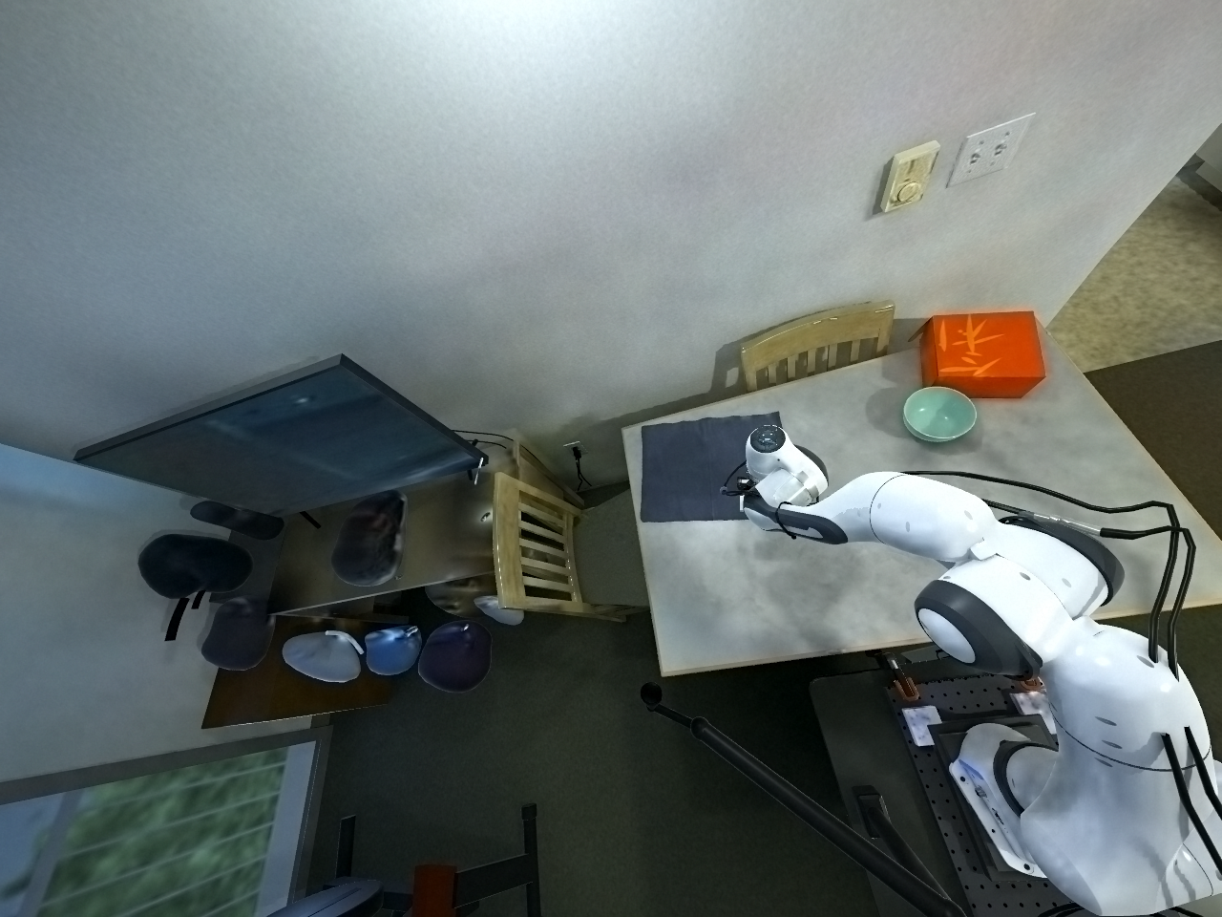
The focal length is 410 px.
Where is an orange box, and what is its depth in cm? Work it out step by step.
Pixel: (1004, 363)
Edge pixels: (975, 313), (978, 398)
Apparent size = √((978 − 975)² + (398 − 313)²) = 85 px
Physical size ≈ 22.3 cm
Depth = focal length × physical size / apparent size = 410 × 22.3 / 85 = 107.6 cm
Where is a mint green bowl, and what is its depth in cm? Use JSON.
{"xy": [950, 419], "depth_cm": 108.3}
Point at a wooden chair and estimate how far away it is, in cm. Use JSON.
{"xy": [816, 329], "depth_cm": 120.3}
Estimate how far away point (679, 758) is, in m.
1.599
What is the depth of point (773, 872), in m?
1.390
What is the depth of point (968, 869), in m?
0.768
